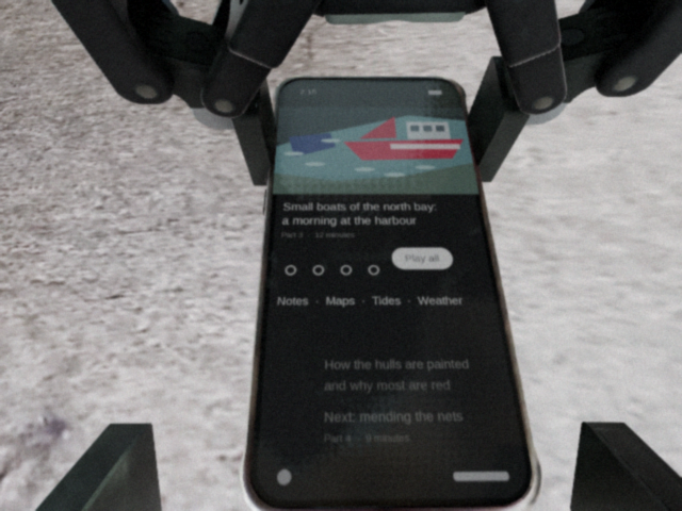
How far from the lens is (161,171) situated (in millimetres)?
261

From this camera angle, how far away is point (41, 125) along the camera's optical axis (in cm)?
28.0

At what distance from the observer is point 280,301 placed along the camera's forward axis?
0.407 feet

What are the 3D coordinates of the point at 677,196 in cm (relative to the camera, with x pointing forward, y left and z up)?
(25.3, -19.4, 3.4)

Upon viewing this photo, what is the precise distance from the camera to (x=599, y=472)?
80mm

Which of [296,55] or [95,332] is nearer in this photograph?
[95,332]

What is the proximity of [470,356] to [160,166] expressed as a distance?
219 millimetres

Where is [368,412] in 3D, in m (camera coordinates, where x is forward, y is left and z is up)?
(0.110, -0.007, -0.040)

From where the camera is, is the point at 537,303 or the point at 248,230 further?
the point at 248,230

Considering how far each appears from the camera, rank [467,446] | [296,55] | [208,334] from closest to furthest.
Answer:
[467,446] → [208,334] → [296,55]

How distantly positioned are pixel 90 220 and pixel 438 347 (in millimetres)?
214

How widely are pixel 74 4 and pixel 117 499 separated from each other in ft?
0.303

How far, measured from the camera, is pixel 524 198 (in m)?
0.252

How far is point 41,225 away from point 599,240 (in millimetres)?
308

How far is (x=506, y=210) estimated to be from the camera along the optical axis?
24.8cm

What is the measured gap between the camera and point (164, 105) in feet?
0.945

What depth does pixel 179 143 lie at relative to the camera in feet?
0.893
